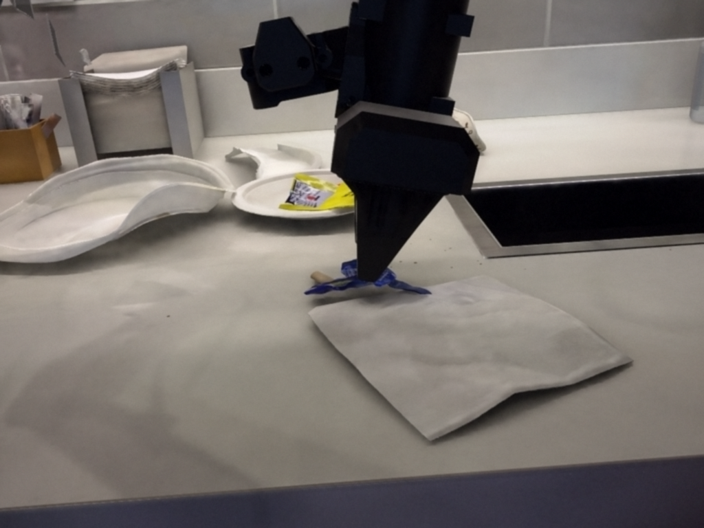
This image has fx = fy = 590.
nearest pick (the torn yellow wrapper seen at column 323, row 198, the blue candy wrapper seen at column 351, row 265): the blue candy wrapper
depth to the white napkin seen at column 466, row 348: 0.29 m
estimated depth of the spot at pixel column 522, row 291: 0.35 m
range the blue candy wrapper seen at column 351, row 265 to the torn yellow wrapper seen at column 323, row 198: 0.17 m
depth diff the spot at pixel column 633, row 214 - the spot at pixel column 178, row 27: -0.27 m
